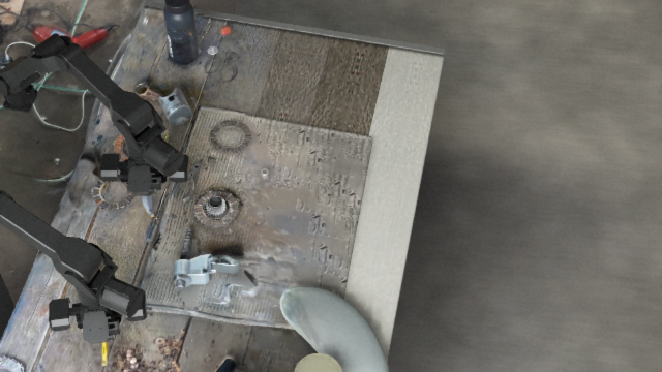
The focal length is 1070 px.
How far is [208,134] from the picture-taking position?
249.3cm

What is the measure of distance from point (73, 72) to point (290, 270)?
0.609 metres

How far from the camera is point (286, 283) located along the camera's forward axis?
2262 millimetres

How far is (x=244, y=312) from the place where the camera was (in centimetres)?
221.9

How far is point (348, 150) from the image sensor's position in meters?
2.476

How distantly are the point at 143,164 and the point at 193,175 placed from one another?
0.208 metres

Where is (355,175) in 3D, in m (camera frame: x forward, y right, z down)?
(2.434, 0.056, -0.025)

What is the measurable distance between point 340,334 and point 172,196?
1.708 ft

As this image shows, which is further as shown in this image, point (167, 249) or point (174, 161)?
point (167, 249)

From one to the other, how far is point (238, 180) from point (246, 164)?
1.87 inches

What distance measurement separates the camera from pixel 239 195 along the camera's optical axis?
7.852ft

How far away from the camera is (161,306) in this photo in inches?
87.40

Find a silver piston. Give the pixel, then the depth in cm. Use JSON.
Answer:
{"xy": [173, 103], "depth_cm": 247.8}

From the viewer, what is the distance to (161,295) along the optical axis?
2.237 meters

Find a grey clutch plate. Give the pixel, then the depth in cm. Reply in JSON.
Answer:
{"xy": [97, 197], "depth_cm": 237.9}

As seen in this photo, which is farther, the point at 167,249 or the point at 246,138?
the point at 246,138

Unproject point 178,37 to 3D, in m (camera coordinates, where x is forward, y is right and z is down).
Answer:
(2.541, -0.364, -0.354)

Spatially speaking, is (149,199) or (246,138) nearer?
(149,199)

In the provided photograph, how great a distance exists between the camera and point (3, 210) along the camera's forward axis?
1918 mm
